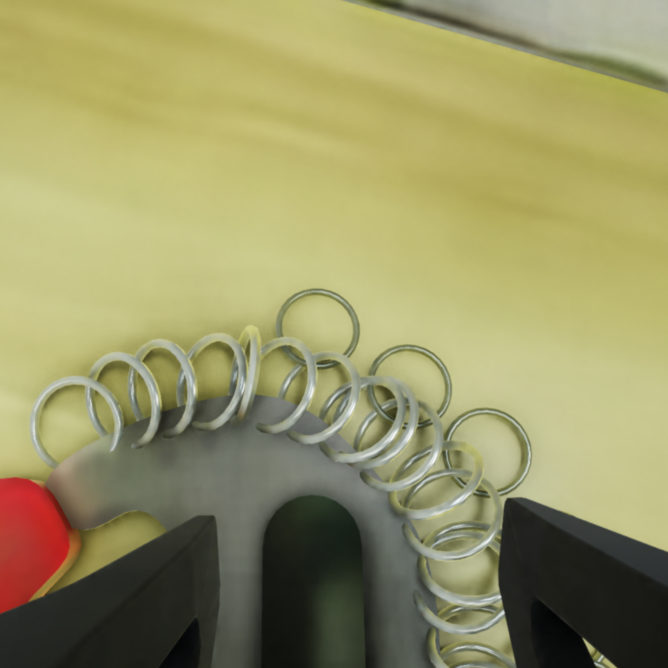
> depth from camera for the grey keyring rack at (152,456)
In cm, please. A rough figure will do. Don't use digits.
Sixteen centimetres
> depth from camera for pixel (382,322)
In cm, please. A rough figure will do. Don't use digits.
Eighteen centimetres
> depth from camera for pixel (635,217)
In cm, please. A rough figure will do. Don't use digits.
Nineteen centimetres
> depth from camera for pixel (168,238)
In cm, please. A rough figure will do. Don't use digits.
Eighteen centimetres
> depth from camera for pixel (470,508)
In cm, please. A rough figure will do. Don't use digits.
Sixteen centimetres
> depth from camera for pixel (661,434)
In cm, please. A rough figure will do. Don't use digits.
Seventeen centimetres
> For this image, determine the depth of pixel (401,500). In cm, please. A rough figure will do. Don't use digits.
Sixteen centimetres
